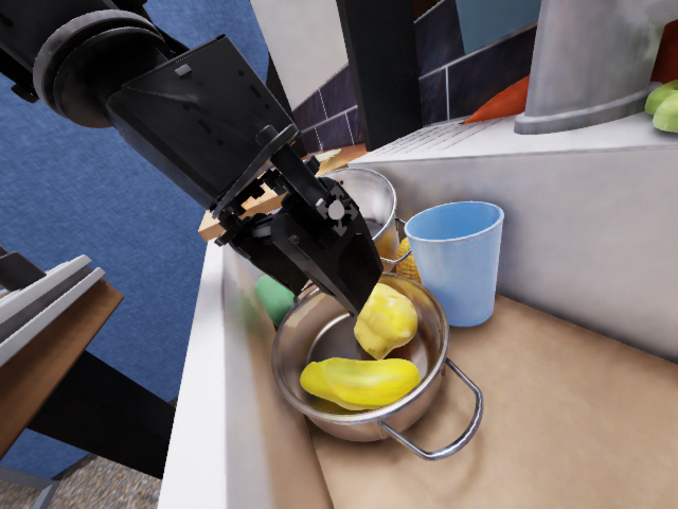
In the depth comparison of the point at (140,499) and the yellow banana at (356,388), the closer one is the yellow banana at (356,388).
Looking at the blue cup at (471,257) and the point at (336,38), what sits nearer the lens is the blue cup at (471,257).
The picture puts the point at (451,175) at a depth of 0.132 m.
From the camera's viewpoint, the farther of the point at (396,81) and the yellow potato at (385,306) is the point at (396,81).
Seen from the camera, the point at (364,3) lies at a depth of 0.189 m.
Relative to the camera, the point at (261,85) sits at a depth of 0.079 m.
